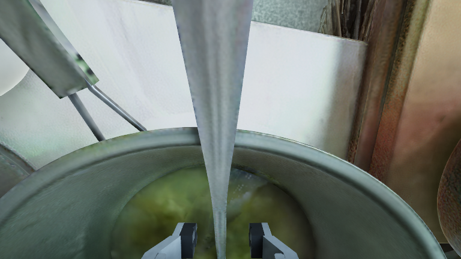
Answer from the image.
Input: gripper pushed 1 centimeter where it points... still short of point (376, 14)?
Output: yes
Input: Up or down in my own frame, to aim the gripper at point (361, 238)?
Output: down
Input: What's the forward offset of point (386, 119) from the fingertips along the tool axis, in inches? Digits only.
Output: 1.1
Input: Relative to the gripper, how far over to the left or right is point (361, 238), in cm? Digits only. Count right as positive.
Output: 11.8
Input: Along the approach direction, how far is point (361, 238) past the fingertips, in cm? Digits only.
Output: 0.7
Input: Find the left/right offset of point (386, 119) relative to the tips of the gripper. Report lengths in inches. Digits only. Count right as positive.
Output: 5.9
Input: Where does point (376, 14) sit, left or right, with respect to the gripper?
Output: right
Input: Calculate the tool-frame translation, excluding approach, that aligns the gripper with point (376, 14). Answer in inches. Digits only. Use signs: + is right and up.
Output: (5.2, 7.0)
